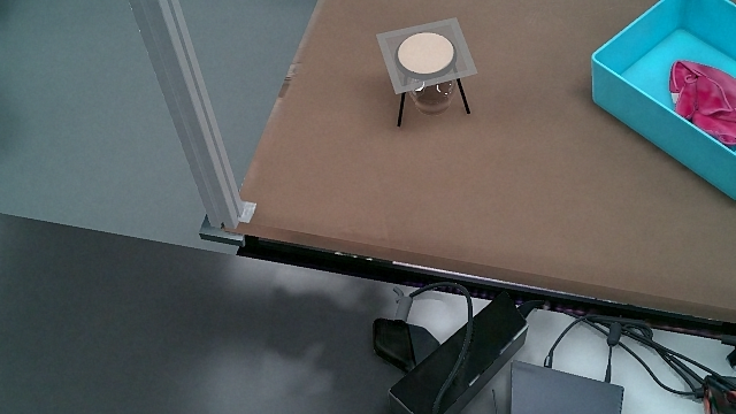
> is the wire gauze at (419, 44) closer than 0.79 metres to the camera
no
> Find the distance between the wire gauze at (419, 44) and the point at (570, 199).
approximately 0.33 metres
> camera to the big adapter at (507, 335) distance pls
approximately 1.34 metres
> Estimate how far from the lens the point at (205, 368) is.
approximately 1.41 metres
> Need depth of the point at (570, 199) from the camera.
approximately 1.50 metres
